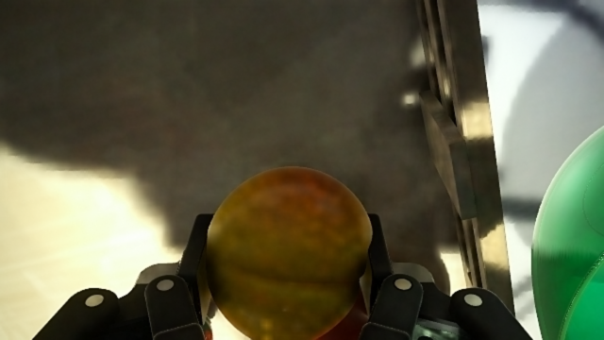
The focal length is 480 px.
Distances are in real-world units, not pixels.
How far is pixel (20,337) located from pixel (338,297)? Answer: 21.0 cm
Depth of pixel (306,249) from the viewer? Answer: 14.4 cm
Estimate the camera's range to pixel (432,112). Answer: 17.4 cm
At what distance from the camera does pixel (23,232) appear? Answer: 23.2 cm
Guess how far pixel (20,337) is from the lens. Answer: 26.6 cm
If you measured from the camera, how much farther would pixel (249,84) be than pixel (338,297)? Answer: 4.3 cm
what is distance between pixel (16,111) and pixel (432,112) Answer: 17.0 cm
